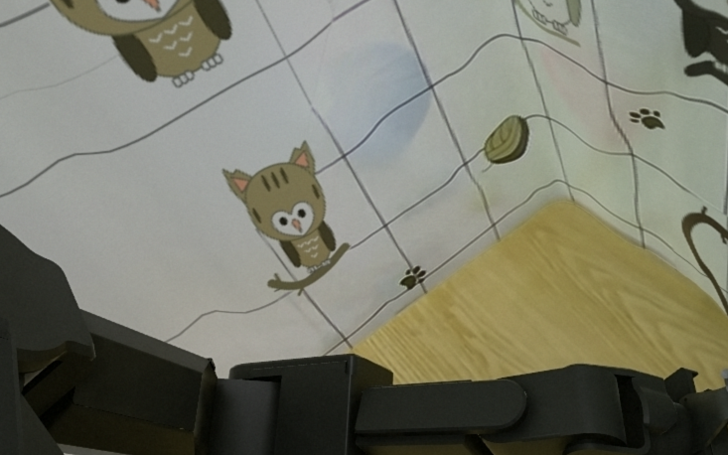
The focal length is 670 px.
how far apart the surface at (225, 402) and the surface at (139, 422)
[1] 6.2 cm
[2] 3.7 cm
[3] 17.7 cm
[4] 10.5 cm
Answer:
3
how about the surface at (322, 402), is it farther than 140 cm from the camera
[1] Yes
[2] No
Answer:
2
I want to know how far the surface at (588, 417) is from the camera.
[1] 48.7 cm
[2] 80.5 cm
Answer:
1
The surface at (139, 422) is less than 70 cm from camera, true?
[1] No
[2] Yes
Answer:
2
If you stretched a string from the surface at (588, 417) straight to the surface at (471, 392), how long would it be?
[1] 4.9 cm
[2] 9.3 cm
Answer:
2
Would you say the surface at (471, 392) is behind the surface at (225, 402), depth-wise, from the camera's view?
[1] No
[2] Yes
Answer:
1
